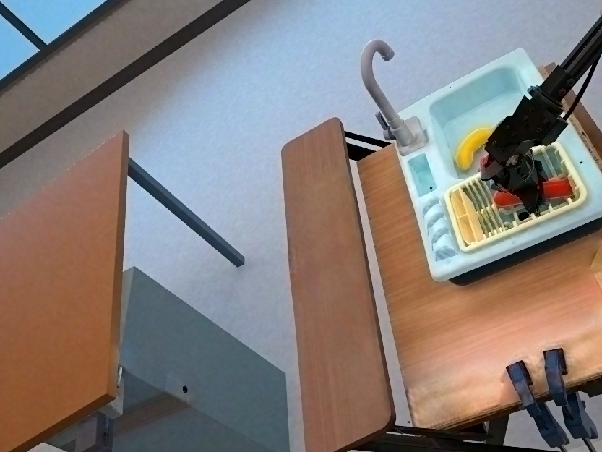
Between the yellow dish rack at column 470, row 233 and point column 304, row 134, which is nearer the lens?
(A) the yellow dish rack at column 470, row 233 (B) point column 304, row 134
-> A
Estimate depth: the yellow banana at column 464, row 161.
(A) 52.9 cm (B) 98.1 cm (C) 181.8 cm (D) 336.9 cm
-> B
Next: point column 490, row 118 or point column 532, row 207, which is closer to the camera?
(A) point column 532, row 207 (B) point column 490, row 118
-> A
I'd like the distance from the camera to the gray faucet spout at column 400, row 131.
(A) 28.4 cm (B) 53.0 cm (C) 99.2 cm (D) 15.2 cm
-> C
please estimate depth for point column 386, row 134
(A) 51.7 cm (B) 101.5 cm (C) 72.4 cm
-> B
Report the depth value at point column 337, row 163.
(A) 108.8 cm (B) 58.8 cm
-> A
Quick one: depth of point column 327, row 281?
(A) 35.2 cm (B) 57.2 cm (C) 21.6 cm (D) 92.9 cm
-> D
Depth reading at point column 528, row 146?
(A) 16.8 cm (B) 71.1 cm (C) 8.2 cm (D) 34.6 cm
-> B
